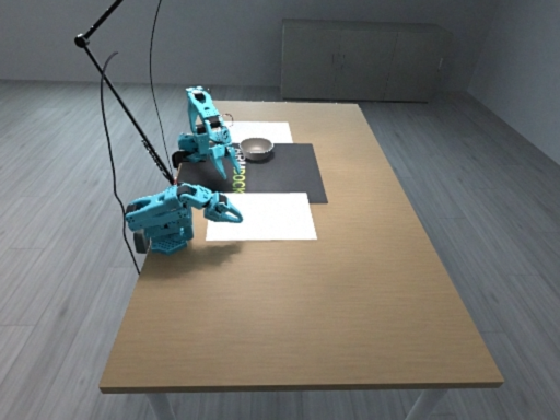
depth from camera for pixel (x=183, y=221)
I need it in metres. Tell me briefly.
Approximately 0.84 m.
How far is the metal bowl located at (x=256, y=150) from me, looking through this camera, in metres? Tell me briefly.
1.31 m or so.
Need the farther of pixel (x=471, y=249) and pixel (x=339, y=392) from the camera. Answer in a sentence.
Pixel (x=471, y=249) is farther.
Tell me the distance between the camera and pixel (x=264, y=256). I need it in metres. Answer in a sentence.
I'd estimate 0.89 m.
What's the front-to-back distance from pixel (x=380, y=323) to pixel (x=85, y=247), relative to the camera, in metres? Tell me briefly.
Around 1.16 m, I think.
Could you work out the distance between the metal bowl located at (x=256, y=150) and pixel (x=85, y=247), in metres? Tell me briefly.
1.22 m
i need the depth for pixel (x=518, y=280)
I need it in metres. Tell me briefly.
Around 1.84 m.
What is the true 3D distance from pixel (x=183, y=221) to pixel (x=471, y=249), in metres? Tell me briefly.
Approximately 1.78 m.
